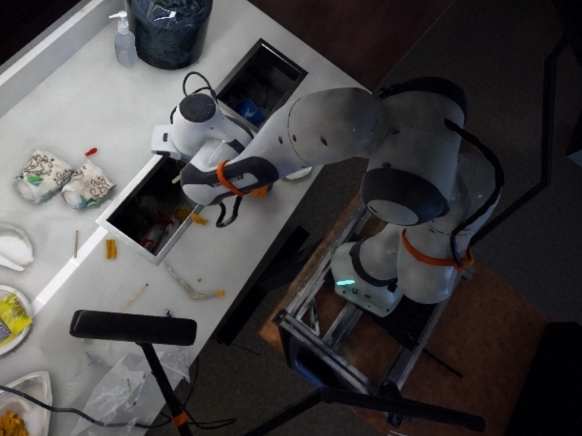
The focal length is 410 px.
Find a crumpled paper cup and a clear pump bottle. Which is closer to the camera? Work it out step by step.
Crumpled paper cup: pixel (95, 183), depth ~ 100.8 cm
Clear pump bottle: pixel (130, 58), depth ~ 112.5 cm
Comparison: 100.8 < 112.5
Answer: crumpled paper cup
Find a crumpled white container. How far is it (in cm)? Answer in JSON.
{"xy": [3, 242], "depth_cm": 95.1}
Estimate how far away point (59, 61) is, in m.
1.095
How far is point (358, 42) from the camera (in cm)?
122.6
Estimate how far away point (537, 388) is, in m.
1.163
